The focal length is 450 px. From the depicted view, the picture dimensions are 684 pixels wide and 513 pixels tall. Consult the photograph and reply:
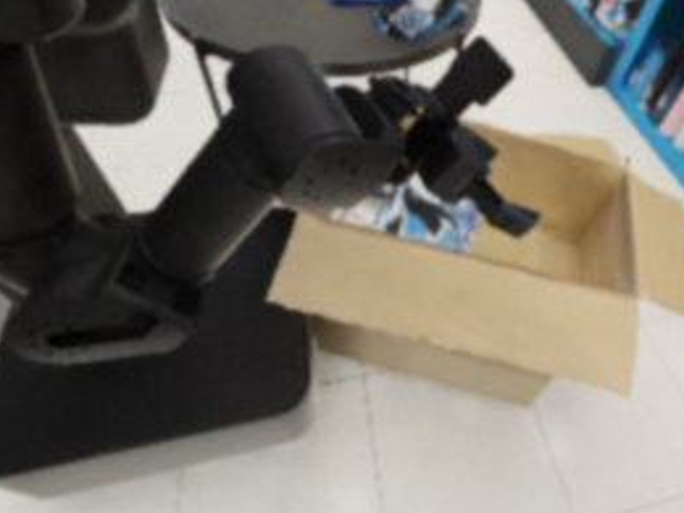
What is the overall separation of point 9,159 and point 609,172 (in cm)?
96.3

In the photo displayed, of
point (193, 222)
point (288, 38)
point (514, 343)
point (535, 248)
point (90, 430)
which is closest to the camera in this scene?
point (193, 222)

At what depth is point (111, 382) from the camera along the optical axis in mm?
1054

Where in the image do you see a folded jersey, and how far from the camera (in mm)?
(416, 11), 956 mm

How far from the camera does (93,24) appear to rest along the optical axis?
0.46m

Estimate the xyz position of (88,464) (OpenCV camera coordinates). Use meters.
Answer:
(-0.439, 0.367, 1.020)

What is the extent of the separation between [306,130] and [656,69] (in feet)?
6.88

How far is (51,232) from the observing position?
42.7cm

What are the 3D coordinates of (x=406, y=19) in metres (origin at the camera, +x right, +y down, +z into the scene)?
(0.153, -0.532, 0.929)

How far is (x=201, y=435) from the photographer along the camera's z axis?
1004mm

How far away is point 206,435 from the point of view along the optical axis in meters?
1.01

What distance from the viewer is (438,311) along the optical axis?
756 millimetres

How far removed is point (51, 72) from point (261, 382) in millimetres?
686

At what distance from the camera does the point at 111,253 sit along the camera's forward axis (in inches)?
18.30

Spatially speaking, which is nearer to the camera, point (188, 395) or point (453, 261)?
point (453, 261)

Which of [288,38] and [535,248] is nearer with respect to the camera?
[288,38]

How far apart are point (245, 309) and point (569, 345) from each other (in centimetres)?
70.7

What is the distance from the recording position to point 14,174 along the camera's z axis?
1.232 feet
